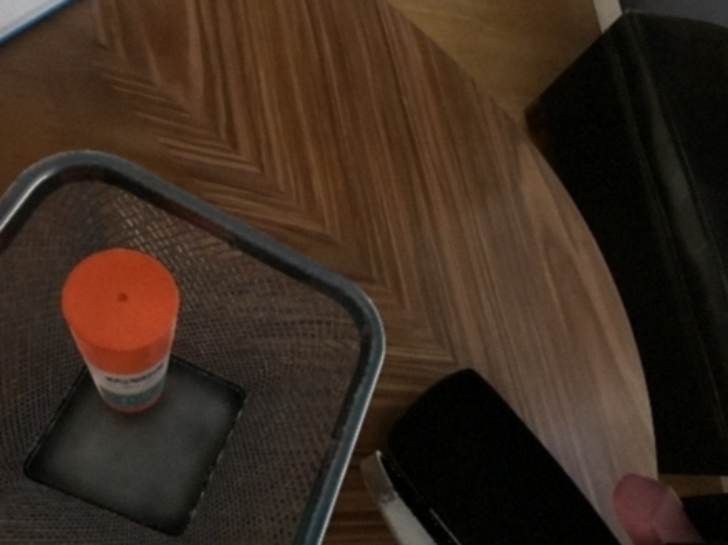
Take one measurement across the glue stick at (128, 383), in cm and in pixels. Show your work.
Actual span ≈ 2.3 cm
Opposite edges: (96, 387), (164, 379)
Span in pixels = √((164 - 96)² + (387 - 379)²) = 68 px
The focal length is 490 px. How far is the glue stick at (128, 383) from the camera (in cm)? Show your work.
Depth = focal length × actual span / span in pixels = 490 × 2.3 / 68 = 16.6 cm
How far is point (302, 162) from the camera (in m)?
0.276
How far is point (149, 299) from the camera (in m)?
0.120
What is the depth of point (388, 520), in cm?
16.7
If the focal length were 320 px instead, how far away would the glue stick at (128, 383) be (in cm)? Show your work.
Depth = focal length × actual span / span in pixels = 320 × 2.3 / 68 = 10.8 cm
